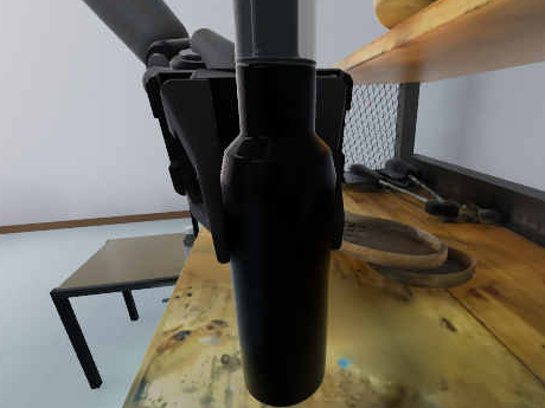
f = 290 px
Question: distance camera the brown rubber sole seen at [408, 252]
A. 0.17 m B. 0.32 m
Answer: B

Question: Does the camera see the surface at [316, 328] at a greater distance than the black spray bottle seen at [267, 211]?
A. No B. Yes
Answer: B

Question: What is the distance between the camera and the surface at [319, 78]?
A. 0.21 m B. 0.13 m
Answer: B

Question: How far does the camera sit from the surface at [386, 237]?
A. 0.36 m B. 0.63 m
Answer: A

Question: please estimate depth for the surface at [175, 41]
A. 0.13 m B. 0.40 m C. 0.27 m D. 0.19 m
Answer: C

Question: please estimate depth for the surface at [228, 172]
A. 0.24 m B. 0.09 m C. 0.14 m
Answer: B

